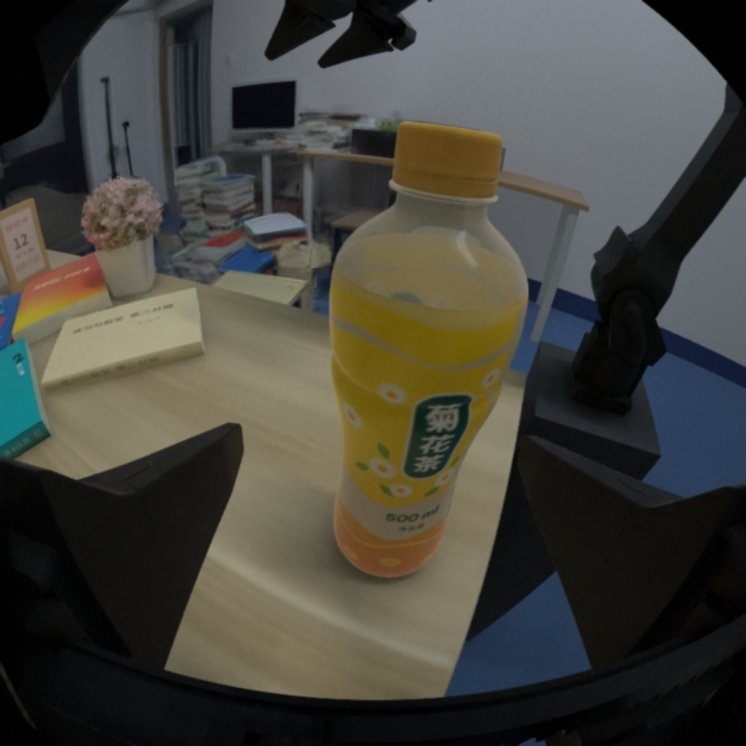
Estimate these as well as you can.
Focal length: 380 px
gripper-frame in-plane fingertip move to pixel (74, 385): 12 in left, then 2 in down
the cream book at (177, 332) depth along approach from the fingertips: 10 in
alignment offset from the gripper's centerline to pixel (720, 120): 11 in right, then 8 in up
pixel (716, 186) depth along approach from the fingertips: 5 in
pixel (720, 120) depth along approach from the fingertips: 5 in
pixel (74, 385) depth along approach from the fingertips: 7 in
